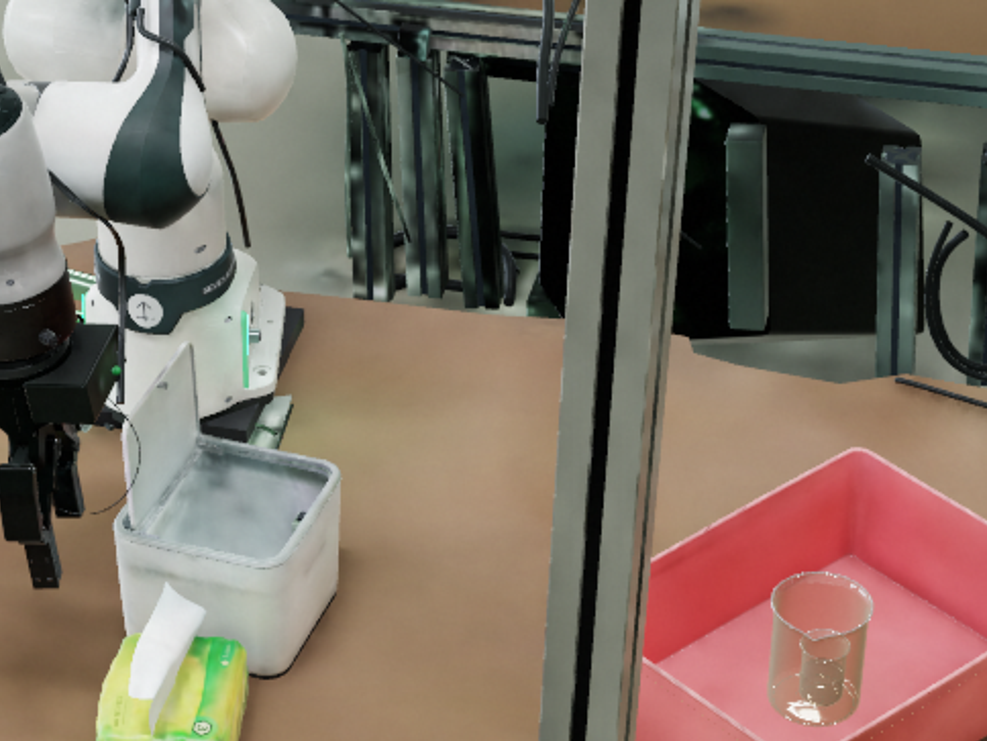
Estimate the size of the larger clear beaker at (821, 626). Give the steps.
Physical span ≈ 11.8 cm
Opposite edges: (817, 726), (824, 571)
Span in pixels = sqrt((824 - 817)^2 + (726 - 571)^2) = 155 px
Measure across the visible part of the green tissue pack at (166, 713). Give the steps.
Physical span ≈ 11.1 cm
Opposite edges: (98, 708), (242, 719)
Span in pixels = sqrt((242 - 98)^2 + (719 - 708)^2) = 144 px
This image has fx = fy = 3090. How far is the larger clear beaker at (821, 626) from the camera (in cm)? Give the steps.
Distance = focal length * physical span / span in pixels = 3090 * 11.8 / 155 = 235.2 cm
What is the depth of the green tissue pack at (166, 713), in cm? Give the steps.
Distance = focal length * physical span / span in pixels = 3090 * 11.1 / 144 = 238.2 cm
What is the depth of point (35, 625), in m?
2.51
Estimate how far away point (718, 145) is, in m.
3.45
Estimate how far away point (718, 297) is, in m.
3.57
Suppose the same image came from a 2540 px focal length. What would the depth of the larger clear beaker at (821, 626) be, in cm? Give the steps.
Distance = focal length * physical span / span in pixels = 2540 * 11.8 / 155 = 193.4 cm
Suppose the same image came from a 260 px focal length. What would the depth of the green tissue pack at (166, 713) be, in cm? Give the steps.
Distance = focal length * physical span / span in pixels = 260 * 11.1 / 144 = 20.0 cm
